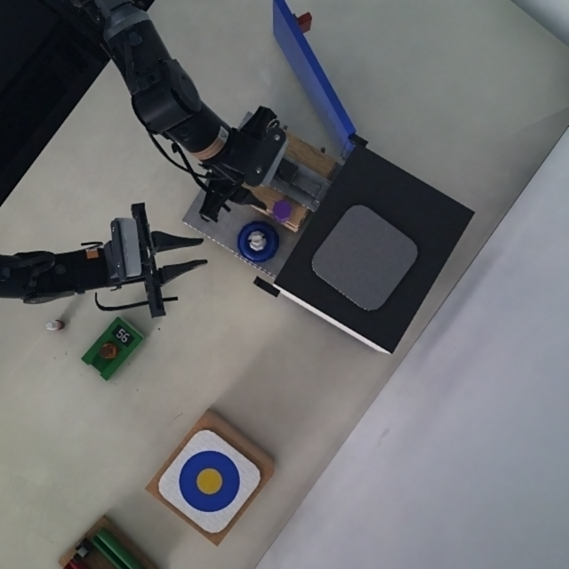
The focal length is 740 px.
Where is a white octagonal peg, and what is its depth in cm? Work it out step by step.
Pixel: (267, 241)
Edges: (240, 242), (275, 242)
Apparent span = 275 − 240 = 35 px
True span ≈ 5.6 cm
Depth = focal length × true span ÷ apparent span = 740 × 5.6 ÷ 35 = 118.4 cm
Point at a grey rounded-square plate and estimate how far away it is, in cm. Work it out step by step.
Pixel: (352, 248)
Edges: (330, 232), (398, 282)
Apparent span = √((398 − 330)² + (282 − 232)²) = 84 px
True span ≈ 12.1 cm
Depth = focal length × true span ÷ apparent span = 740 × 12.1 ÷ 84 = 106.6 cm
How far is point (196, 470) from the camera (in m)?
1.111
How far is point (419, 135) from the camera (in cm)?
125.1
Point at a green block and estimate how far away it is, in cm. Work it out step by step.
Pixel: (124, 332)
Edges: (99, 336), (127, 360)
Apparent span = √((127 − 99)² + (360 − 336)²) = 37 px
True span ≈ 5.9 cm
Depth = focal length × true span ÷ apparent span = 740 × 5.9 ÷ 37 = 118.0 cm
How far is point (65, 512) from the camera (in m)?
1.212
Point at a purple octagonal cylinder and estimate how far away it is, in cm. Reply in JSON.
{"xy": [284, 214], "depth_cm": 108.7}
